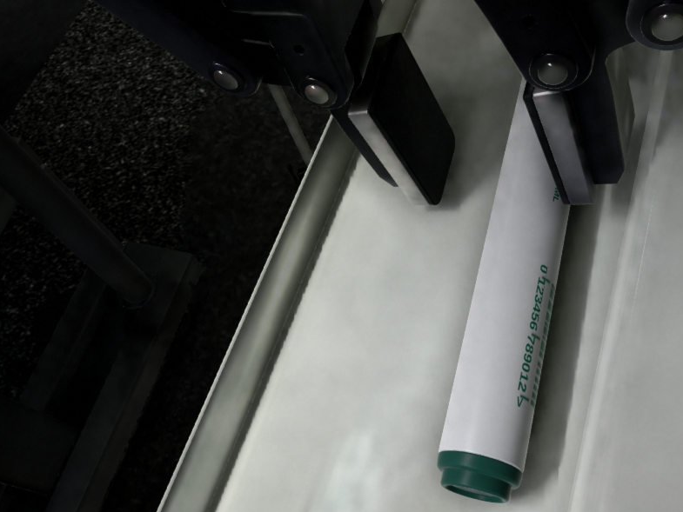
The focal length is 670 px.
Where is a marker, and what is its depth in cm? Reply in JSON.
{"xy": [525, 254], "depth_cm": 14.2}
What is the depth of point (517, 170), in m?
0.152
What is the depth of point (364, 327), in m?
0.156
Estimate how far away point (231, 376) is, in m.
0.146
